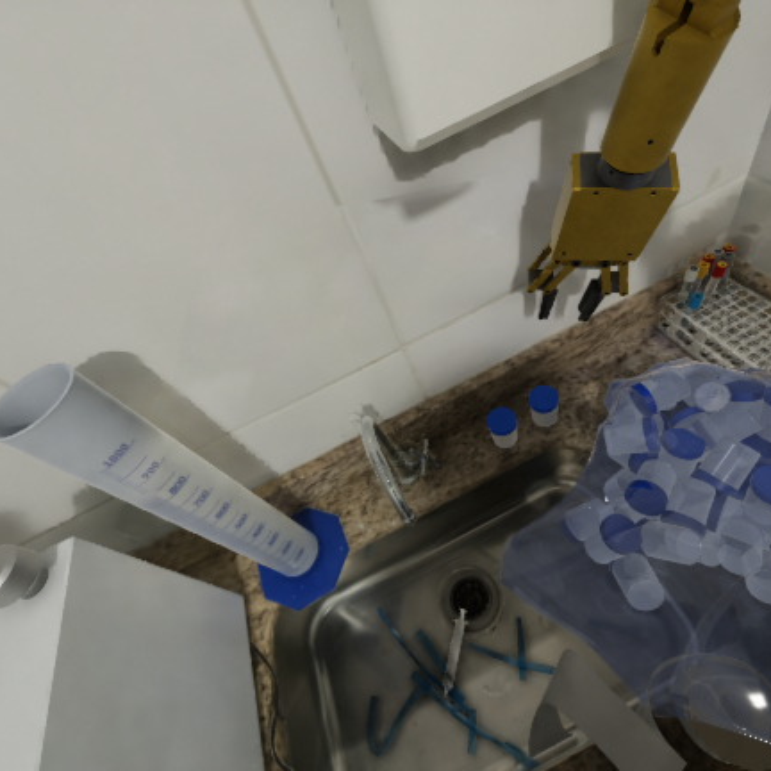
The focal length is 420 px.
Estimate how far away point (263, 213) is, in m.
0.396
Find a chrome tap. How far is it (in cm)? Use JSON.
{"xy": [402, 511], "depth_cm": 47.4}
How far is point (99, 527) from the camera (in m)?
0.598
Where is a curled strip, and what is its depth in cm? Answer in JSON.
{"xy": [614, 732], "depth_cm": 42.7}
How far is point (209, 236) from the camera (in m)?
0.392
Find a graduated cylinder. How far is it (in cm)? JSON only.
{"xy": [150, 475], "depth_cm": 37.8}
